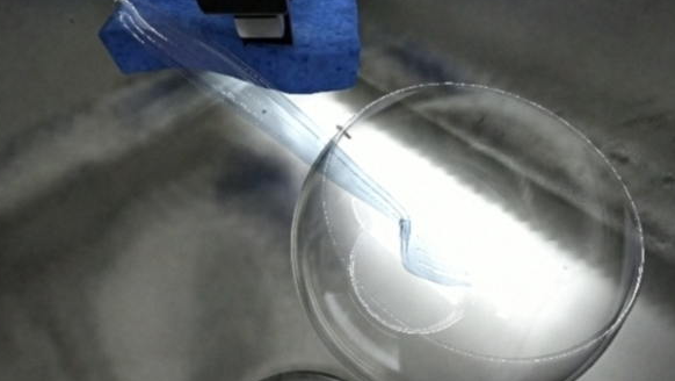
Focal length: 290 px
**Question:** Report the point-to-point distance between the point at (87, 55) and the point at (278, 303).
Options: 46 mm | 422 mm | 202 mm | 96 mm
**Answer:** 202 mm

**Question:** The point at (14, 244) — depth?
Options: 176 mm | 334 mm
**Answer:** 176 mm

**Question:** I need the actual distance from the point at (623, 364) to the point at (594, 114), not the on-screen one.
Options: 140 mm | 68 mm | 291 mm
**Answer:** 140 mm

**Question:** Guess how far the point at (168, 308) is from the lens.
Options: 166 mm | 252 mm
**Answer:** 166 mm

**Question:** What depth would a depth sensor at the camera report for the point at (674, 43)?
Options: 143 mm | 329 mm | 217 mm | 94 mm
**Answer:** 143 mm

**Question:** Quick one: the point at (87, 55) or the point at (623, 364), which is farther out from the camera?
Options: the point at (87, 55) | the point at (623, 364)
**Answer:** the point at (87, 55)

